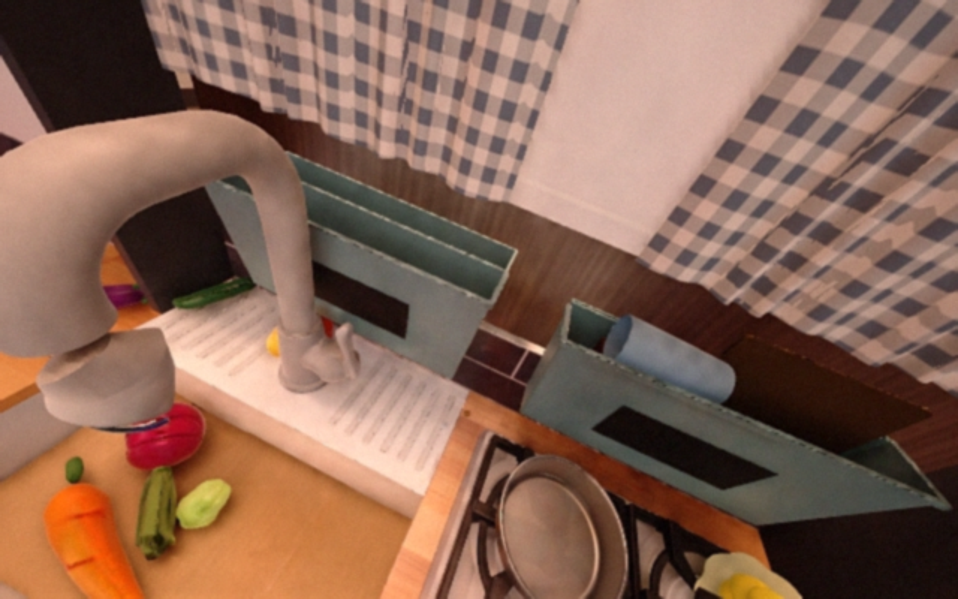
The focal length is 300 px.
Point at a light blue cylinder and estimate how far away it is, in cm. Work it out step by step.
Pixel: (654, 348)
Edges: (662, 380), (680, 340)
Apparent span = sqrt((680 - 662)^2 + (380 - 340)^2) = 44 px
Physical span ≈ 2.9 cm
Depth = focal length * physical span / apparent span = 300 * 2.9 / 44 = 19.8 cm
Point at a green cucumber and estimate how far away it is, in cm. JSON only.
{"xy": [231, 291], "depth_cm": 33.4}
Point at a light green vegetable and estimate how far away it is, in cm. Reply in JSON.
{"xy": [199, 515], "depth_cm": 25.0}
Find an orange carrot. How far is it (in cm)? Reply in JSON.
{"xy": [105, 560], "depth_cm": 22.0}
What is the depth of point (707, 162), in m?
0.16
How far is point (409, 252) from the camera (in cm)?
25.5
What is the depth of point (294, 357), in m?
0.26
